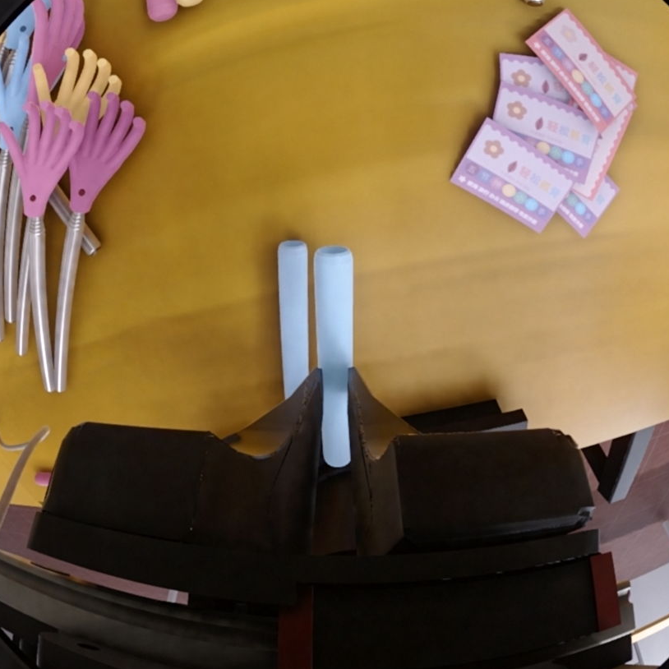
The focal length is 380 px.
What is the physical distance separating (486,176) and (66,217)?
0.203m

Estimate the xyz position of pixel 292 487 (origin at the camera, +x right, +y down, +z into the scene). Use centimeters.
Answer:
(-1.0, 3.4, 8.1)

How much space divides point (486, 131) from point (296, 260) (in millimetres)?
101

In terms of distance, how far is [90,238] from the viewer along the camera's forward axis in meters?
0.165

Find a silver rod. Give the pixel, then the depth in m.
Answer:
(2, 183), 0.136 m

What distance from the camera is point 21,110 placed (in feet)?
0.391

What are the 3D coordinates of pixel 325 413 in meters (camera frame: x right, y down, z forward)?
(-0.004, 0.033, 0.158)

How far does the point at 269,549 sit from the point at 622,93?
0.216 meters

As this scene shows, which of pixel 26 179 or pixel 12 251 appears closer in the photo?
pixel 26 179

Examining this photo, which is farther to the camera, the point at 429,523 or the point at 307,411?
the point at 307,411

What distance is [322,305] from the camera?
0.439 ft

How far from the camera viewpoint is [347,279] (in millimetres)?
130

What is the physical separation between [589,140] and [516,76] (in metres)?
0.045

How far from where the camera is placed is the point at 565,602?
23 millimetres

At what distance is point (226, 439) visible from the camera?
7.5 cm

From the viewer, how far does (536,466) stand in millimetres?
31

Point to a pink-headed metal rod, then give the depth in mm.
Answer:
(85, 173), 138 mm

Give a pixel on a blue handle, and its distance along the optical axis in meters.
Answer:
(289, 329), 0.184 meters

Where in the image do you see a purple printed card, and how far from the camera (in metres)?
(500, 162), 0.146 metres

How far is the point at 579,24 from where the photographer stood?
10.6 cm

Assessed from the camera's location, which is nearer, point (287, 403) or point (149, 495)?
point (149, 495)
